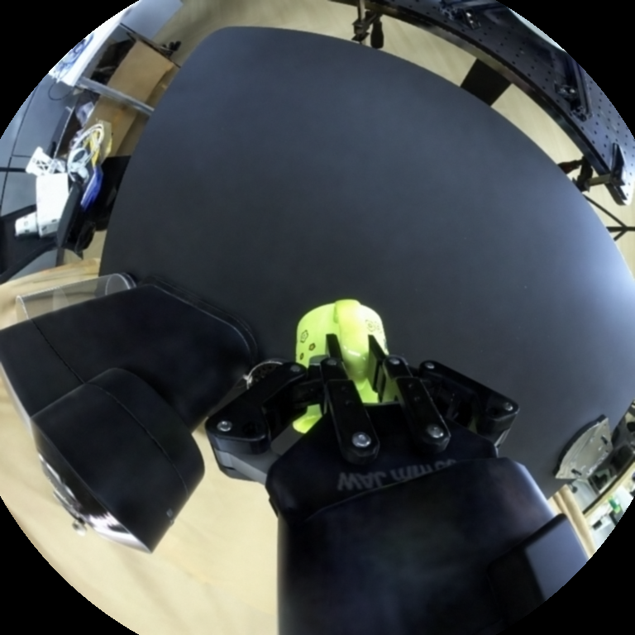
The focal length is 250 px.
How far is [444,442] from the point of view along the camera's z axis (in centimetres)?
6.6

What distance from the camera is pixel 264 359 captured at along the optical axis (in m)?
0.37

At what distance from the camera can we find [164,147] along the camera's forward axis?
0.30m

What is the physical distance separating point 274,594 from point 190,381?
19.51 inches

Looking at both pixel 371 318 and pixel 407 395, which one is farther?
pixel 371 318

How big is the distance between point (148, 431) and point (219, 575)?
390 millimetres

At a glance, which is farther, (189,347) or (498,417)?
(189,347)

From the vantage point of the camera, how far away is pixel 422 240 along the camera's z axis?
283mm

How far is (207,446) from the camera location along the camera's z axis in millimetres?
460

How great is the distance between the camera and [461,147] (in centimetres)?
23.7

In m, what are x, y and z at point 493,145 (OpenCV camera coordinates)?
(0.239, -0.233, 0.225)

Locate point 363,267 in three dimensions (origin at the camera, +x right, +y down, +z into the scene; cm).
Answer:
(5.7, -6.2, 30.6)

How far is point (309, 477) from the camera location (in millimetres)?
62

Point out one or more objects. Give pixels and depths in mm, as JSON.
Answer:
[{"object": "silver metal plate", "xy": [567, 449], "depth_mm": 298}, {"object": "black coffee machine", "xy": [125, 396], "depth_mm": 139}]

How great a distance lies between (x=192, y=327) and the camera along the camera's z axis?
0.975 feet

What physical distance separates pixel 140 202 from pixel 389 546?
19.97 inches

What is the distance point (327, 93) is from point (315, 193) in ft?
0.52

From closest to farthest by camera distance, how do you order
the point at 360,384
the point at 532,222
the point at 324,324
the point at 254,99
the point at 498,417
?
the point at 498,417
the point at 360,384
the point at 324,324
the point at 532,222
the point at 254,99
